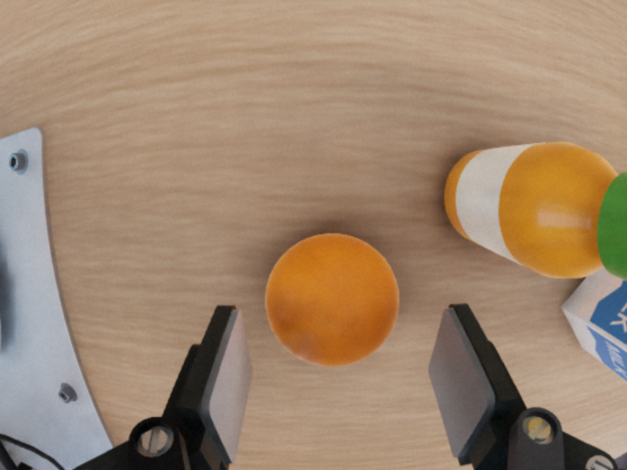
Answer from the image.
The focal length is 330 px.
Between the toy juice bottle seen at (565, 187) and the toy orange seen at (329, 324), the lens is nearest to the toy juice bottle.
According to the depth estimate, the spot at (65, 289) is 0.150 m from the camera.
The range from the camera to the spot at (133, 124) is 0.134 m.
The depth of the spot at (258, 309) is 0.148 m.
